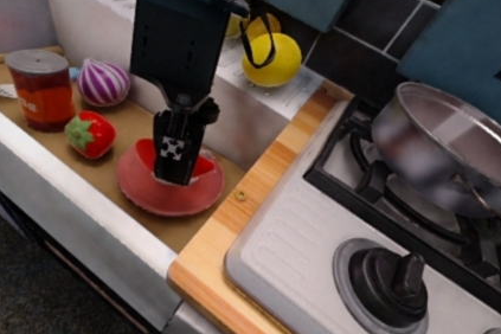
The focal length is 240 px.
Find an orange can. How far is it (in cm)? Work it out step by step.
Location: (37, 101)
Opposite edges: (34, 50), (47, 133)
Size in the image = sqrt((47 - 34)^2 + (133 - 50)^2) = 84 px
Actual size ≈ 7.4 cm
Distance from the camera = focal length * actual size / size in the image = 240 * 7.4 / 84 = 21.1 cm
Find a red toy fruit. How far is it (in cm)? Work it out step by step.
Location: (95, 132)
Opposite edges: (75, 148), (105, 119)
Size in the image = sqrt((105 - 75)^2 + (148 - 119)^2) = 42 px
Actual size ≈ 3.5 cm
Distance from the camera = focal length * actual size / size in the image = 240 * 3.5 / 42 = 20.0 cm
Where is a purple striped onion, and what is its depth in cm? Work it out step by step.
Location: (106, 77)
Opposite edges: (97, 106), (107, 62)
Size in the image = sqrt((107 - 97)^2 + (106 - 62)^2) = 45 px
Actual size ≈ 4.9 cm
Distance from the camera = focal length * actual size / size in the image = 240 * 4.9 / 45 = 26.1 cm
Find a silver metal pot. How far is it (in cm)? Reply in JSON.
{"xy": [474, 179], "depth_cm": 11.7}
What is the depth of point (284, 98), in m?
0.232
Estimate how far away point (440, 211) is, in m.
0.161
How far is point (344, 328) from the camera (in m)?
0.103
